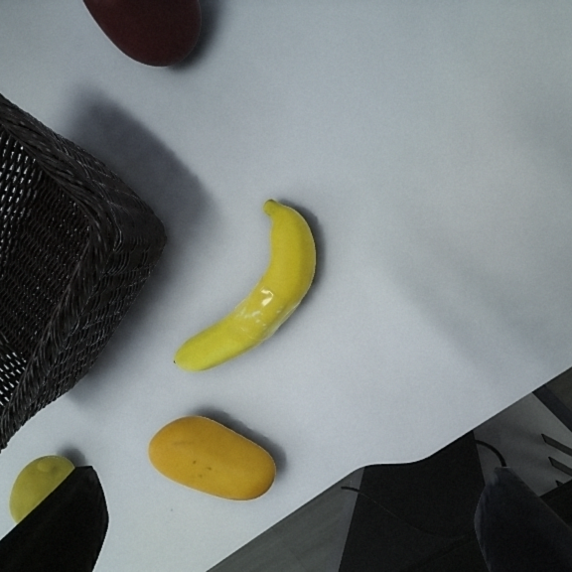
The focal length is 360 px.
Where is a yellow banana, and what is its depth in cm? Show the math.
Pixel: (210, 346)
Edges: (214, 367), (303, 218)
Apparent size = sqrt((303 - 214)^2 + (367 - 218)^2) = 174 px
True size ≈ 14.6 cm
Depth = focal length * true size / apparent size = 360 * 14.6 / 174 = 30.2 cm
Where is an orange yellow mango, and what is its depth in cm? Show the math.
Pixel: (208, 447)
Edges: (157, 432), (269, 488)
Apparent size = sqrt((269 - 157)^2 + (488 - 432)^2) = 125 px
True size ≈ 11.2 cm
Depth = focal length * true size / apparent size = 360 * 11.2 / 125 = 32.3 cm
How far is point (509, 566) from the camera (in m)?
0.081
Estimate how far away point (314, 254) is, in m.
0.278
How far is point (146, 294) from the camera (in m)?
0.357
